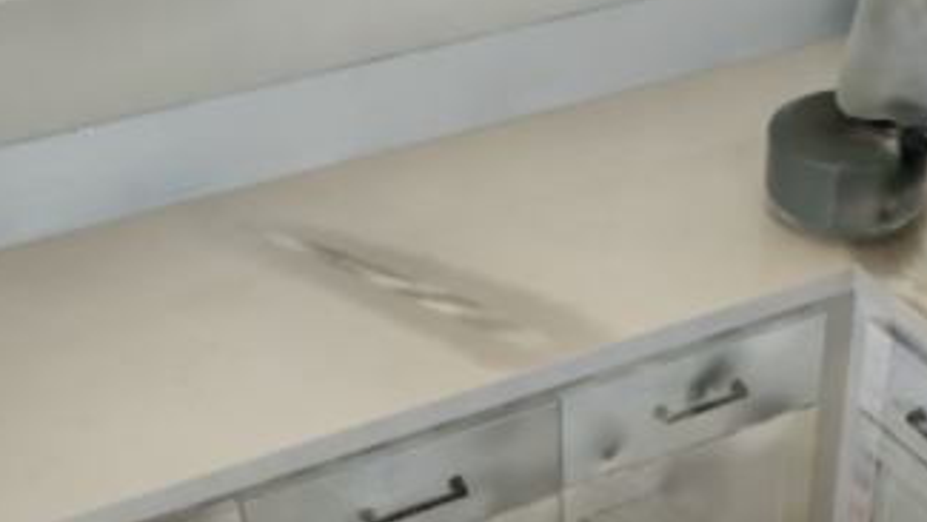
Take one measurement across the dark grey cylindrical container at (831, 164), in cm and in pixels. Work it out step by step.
Real span ≈ 24.6 cm
Endpoints: (767, 140), (923, 200)
Span in the image = √((923 - 767)² + (200 - 140)²) = 167 px
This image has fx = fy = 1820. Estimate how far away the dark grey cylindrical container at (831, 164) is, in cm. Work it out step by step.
Distance = focal length · real span / span in the image = 1820 · 24.6 / 167 = 268.1 cm
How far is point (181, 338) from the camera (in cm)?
246.3
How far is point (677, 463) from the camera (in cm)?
270.6
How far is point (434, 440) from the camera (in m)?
2.428
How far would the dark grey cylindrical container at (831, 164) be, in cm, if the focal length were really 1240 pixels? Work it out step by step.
Distance = focal length · real span / span in the image = 1240 · 24.6 / 167 = 182.7 cm
